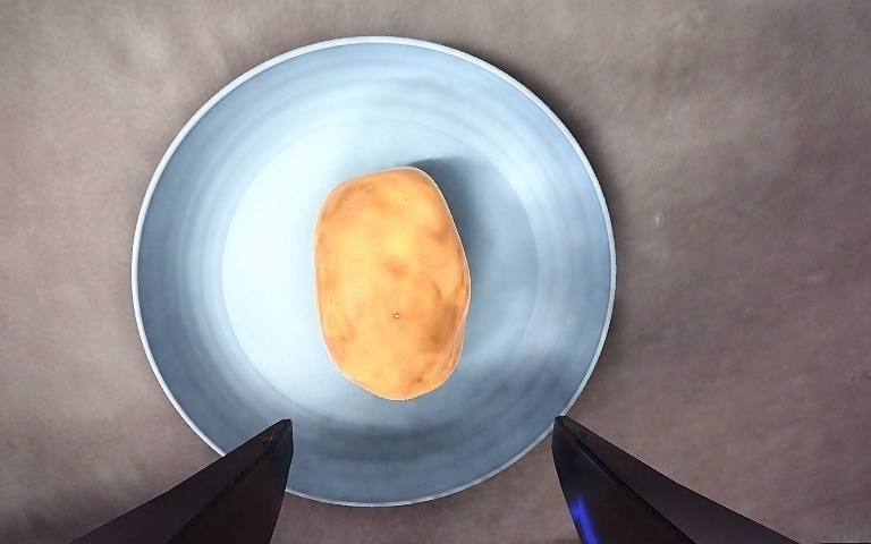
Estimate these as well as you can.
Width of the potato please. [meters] 0.056 meters
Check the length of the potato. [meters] 0.086 meters
